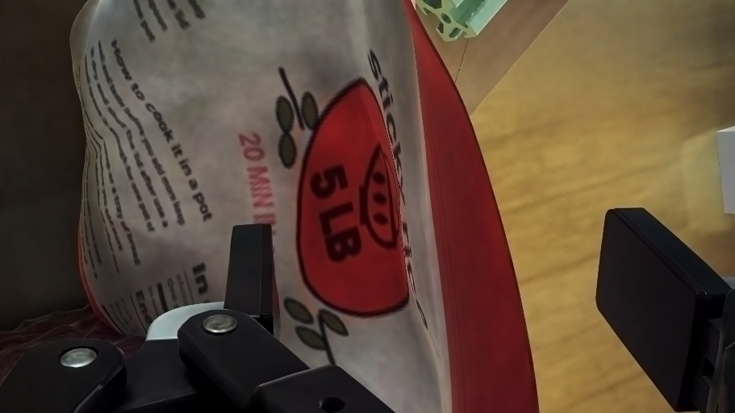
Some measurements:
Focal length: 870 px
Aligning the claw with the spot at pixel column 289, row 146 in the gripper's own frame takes 0.026 metres left and 0.011 metres down.
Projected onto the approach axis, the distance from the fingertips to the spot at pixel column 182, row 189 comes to 0.122 metres.
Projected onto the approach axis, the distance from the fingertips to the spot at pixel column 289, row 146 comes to 0.104 metres.
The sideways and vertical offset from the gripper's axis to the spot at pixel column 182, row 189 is 0.061 metres left and 0.031 metres down.
